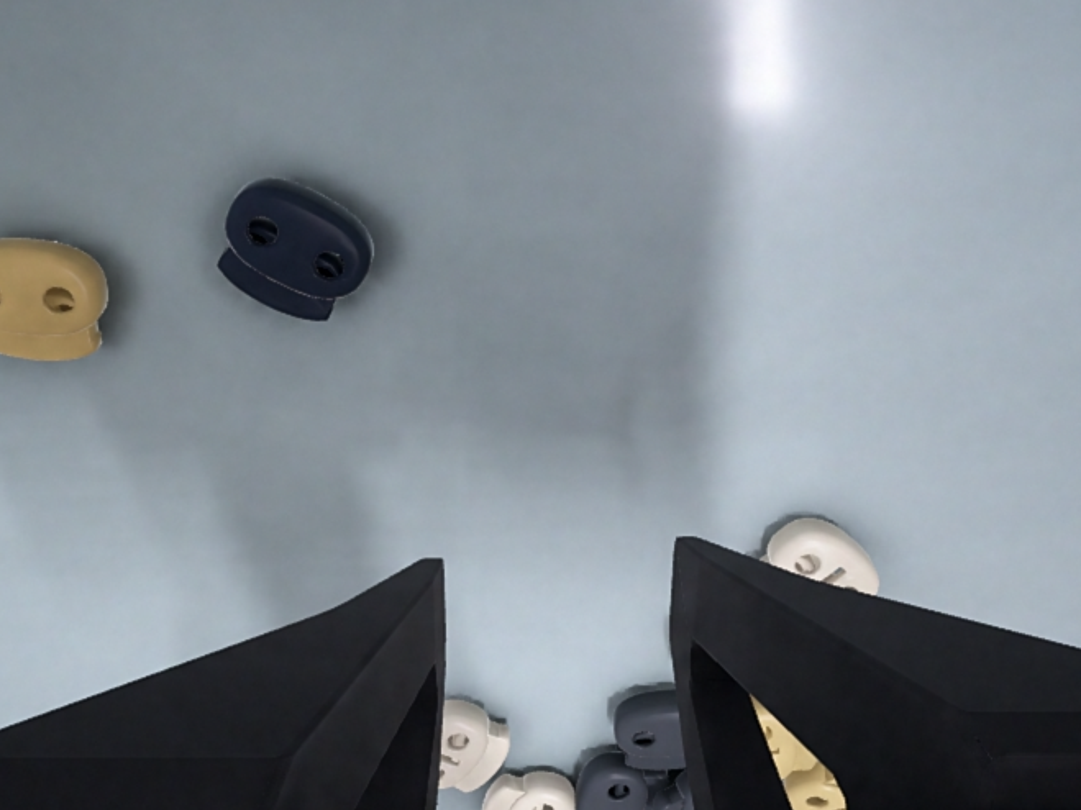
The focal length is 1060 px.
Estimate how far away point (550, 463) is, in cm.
16.3
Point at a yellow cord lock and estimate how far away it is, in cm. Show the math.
Location: (5, 291)
Opposite edges: (29, 239), (29, 359)
Size in pixels = 359 - 239 = 120 px
Physical size ≈ 1.7 cm
Distance = focal length · physical size / size in pixels = 1060 · 1.7 / 120 = 15.0 cm
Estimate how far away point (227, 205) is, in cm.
14.2
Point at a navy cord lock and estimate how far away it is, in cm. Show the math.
Location: (312, 273)
Opposite edges: (226, 216), (360, 283)
Size in pixels = √((360 - 226)² + (283 - 216)²) = 150 px
Physical size ≈ 1.9 cm
Distance = focal length · physical size / size in pixels = 1060 · 1.9 / 150 = 13.4 cm
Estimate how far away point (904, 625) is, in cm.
7.5
